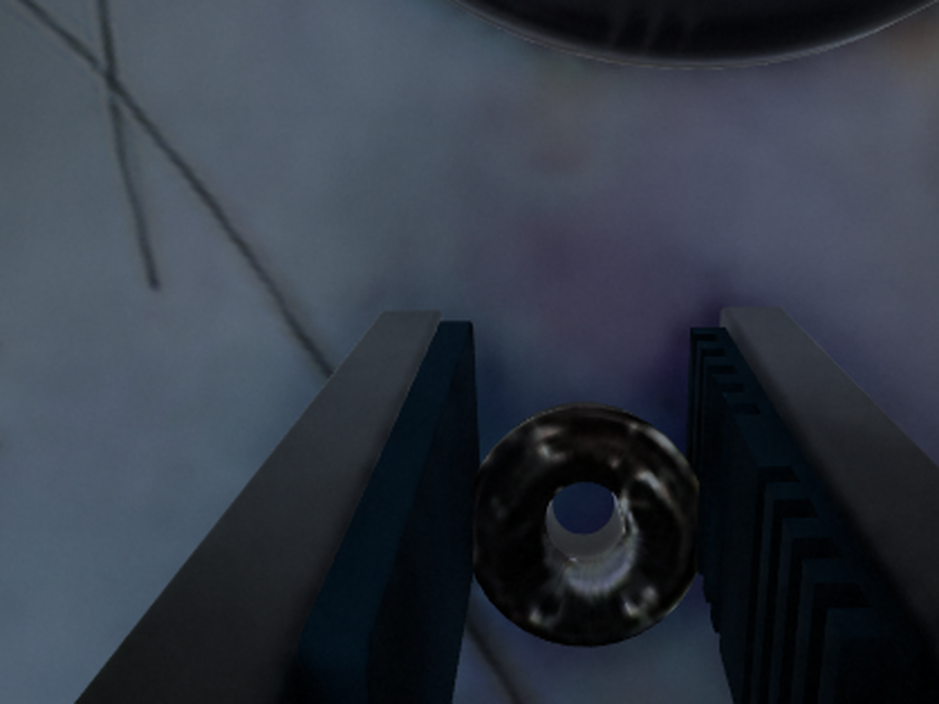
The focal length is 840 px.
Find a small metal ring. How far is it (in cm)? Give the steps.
Pixel: (579, 601)
Edge pixels: (586, 401), (586, 647)
Size in pixels = 647 - 401 = 246 px
Physical size ≈ 2.3 cm
Depth = focal length × physical size / size in pixels = 840 × 2.3 / 246 = 7.9 cm
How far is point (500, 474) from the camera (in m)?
0.08
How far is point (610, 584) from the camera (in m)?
0.08
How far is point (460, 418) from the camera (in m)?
0.07
